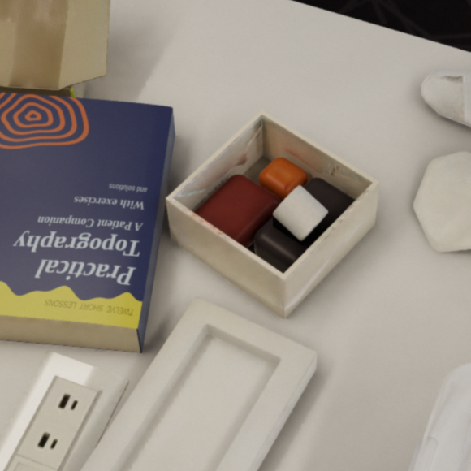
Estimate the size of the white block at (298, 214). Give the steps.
Real span ≈ 3.4 cm
Opposite edges: (286, 228), (314, 197)
Apparent span = √((314 − 286)² + (228 − 197)²) = 42 px
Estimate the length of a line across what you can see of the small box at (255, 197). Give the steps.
Real span ≈ 14.5 cm
Opposite edges: (205, 161), (342, 258)
Apparent span = √((342 − 205)² + (258 − 161)²) = 168 px
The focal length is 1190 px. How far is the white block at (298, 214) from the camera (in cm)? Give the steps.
Distance from the camera = focal length × real span / apparent span = 1190 × 3.4 / 42 = 96.3 cm
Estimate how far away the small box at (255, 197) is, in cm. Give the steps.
Distance from the camera = focal length × real span / apparent span = 1190 × 14.5 / 168 = 102.7 cm
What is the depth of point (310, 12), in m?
1.211
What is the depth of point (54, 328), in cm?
98.9
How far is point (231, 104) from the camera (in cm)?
115.0
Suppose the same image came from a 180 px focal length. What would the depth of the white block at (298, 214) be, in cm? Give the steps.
Distance from the camera = focal length × real span / apparent span = 180 × 3.4 / 42 = 14.6 cm
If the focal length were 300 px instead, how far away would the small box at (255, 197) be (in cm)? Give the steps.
Distance from the camera = focal length × real span / apparent span = 300 × 14.5 / 168 = 25.9 cm
